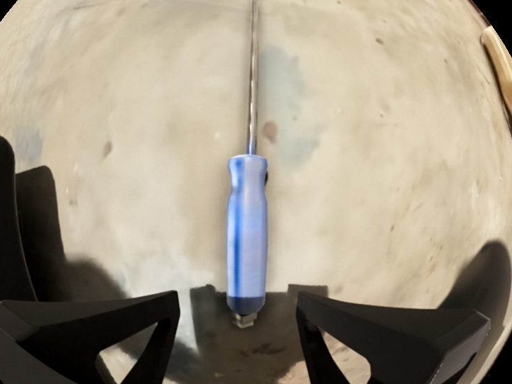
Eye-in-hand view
**sideways + vertical offset from gripper axis to the point at (241, 183)
In centimeters, please. Answer in a sentence.**
That's 0.2 centimeters to the right and 5.5 centimeters up.

**How far is the blue screwdriver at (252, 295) displaced sideways from the gripper fingers? In centimeters, please. Tell me briefly.**
Roughly 0.8 centimeters to the right for the blue screwdriver.

**In the wrist cam view, is the point at (232, 198) up or down from where the gripper points, and by how much? In centimeters, please. Answer in a sentence.**
Go 4.7 centimeters up.

**In the left-right direction, how far is the point at (232, 198) from the fingers? In centimeters, please. Tell me briefly.**
About 0.4 centimeters to the left.

**How far do the arm's fingertips sit from the point at (255, 230)? In centimeters, please. Answer in a sentence.**
The point at (255, 230) is 4.3 centimeters away.

**distance camera the point at (241, 183)
In centimeters, please. Tell me briefly.**
Depth: 11.6 centimeters.

**How far should the end effector advance along its axis to be level with the blue screwdriver? In centimeters, please. Tell me briefly.**
Approx. 2.8 centimeters.

